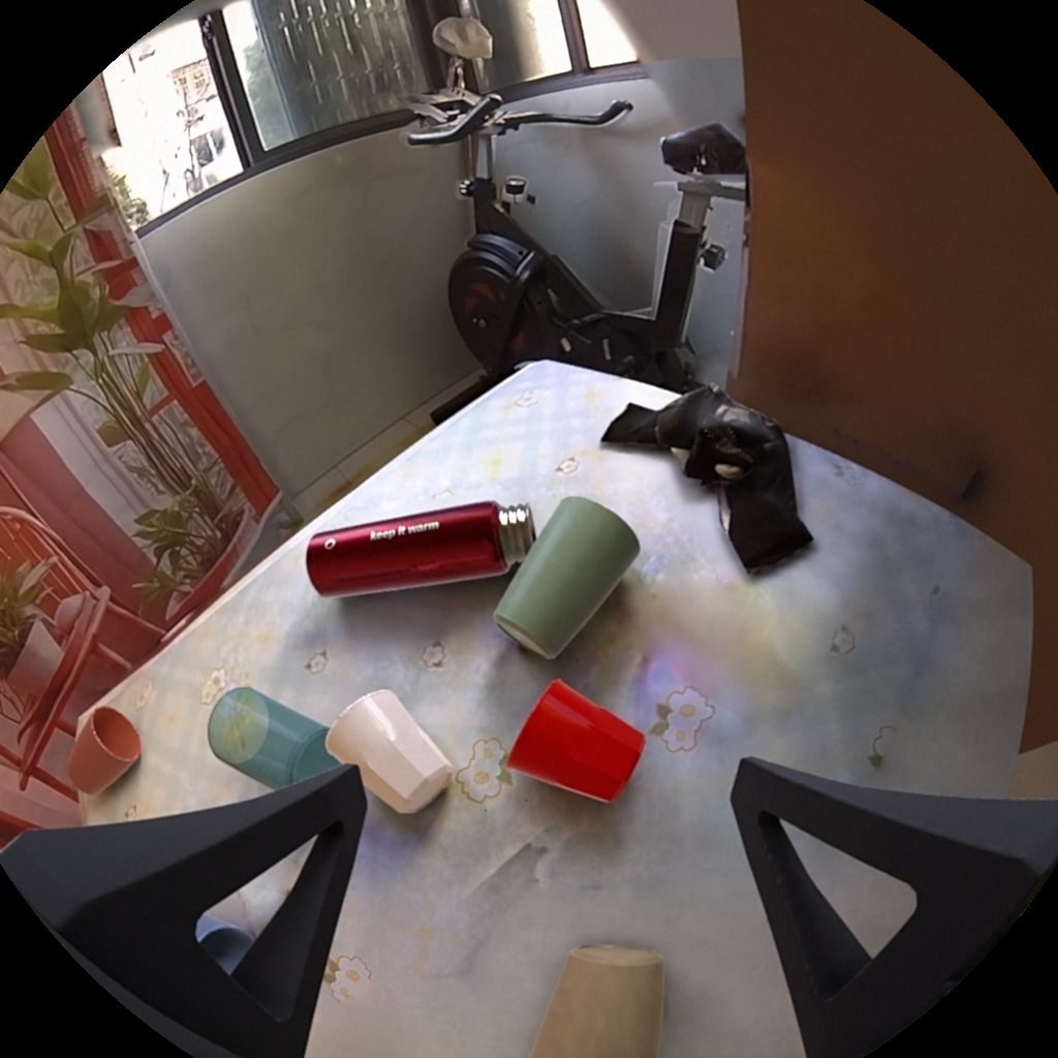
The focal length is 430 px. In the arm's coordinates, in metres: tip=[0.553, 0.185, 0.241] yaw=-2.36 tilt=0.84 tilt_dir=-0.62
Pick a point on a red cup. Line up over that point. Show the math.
Red cup: pixel (592, 735)
Spot straight below the gripper: (594, 818)
Gap right in the image ≈ 0.004 m
Gap up in the image ≈ 0.045 m
Image right, in the arm's axes = (cos(yaw), sin(yaw)) = (cos(-2.36), sin(-2.36)) = (-0.710, -0.704)
Image up, in the arm's axes = (-sin(yaw), cos(yaw)) = (0.704, -0.710)
Move = gap right × image right + gap up × image up = 0.004 × (-0.710, -0.704) + 0.045 × (0.704, -0.710) = (0.029, -0.035) m
New position = tip + move = (0.553, 0.185) + (0.029, -0.035) = (0.582, 0.150) m
Distance to move = √(0.029² + (-0.035)²) = 0.045 m
Already lined up (within 0.02 m)? 0.045 ≥ 0.02, so no
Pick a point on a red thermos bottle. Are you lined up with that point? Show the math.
Red thermos bottle: pixel (375, 554)
Spot straight below the gripper: (594, 818)
Gap right in the image ≈ -0.156 m
Gap up in the image ≈ 0.192 m
Image right, in the arm's axes = (cos(yaw), sin(yaw)) = (cos(-2.36), sin(-2.36)) = (-0.710, -0.704)
Image up, in the arm's axes = (-sin(yaw), cos(yaw)) = (0.704, -0.710)
Move = gap right × image right + gap up × image up = -0.156 × (-0.710, -0.704) + 0.192 × (0.704, -0.710) = (0.246, -0.026) m
New position = tip + move = (0.553, 0.185) + (0.246, -0.026) = (0.799, 0.159) m
Distance to move = √(0.246² + (-0.026)²) = 0.247 m
Lined up (within 0.02 m)? 0.247 ≥ 0.02, so no
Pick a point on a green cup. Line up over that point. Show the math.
Green cup: pixel (601, 549)
Spot straight below the gripper: (594, 818)
Gap right in the image ≈ 0.021 m
Gap up in the image ≈ 0.167 m
Image right, in the arm's axes = (cos(yaw), sin(yaw)) = (cos(-2.36), sin(-2.36)) = (-0.710, -0.704)
Image up, in the arm's axes = (-sin(yaw), cos(yaw)) = (0.704, -0.710)
Move = gap right × image right + gap up × image up = 0.021 × (-0.710, -0.704) + 0.167 × (0.704, -0.710) = (0.103, -0.133) m
New position = tip + move = (0.553, 0.185) + (0.103, -0.133) = (0.656, 0.052) m
Distance to move = √(0.103² + (-0.133)²) = 0.168 m
Already lined up (within 0.02 m)? 0.168 ≥ 0.02, so no
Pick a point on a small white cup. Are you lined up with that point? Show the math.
Small white cup: pixel (367, 740)
Spot straight below the gripper: (594, 818)
Gap right in the image ≈ -0.132 m
Gap up in the image ≈ 0.042 m
Image right, in the arm's axes = (cos(yaw), sin(yaw)) = (cos(-2.36), sin(-2.36)) = (-0.710, -0.704)
Image up, in the arm's axes = (-sin(yaw), cos(yaw)) = (0.704, -0.710)
Move = gap right × image right + gap up × image up = -0.132 × (-0.710, -0.704) + 0.042 × (0.704, -0.710) = (0.123, 0.063) m
New position = tip + move = (0.553, 0.185) + (0.123, 0.063) = (0.676, 0.248) m
Distance to move = √(0.123² + 0.063²) = 0.138 m
Lined up (within 0.02 m)? 0.138 ≥ 0.02, so no
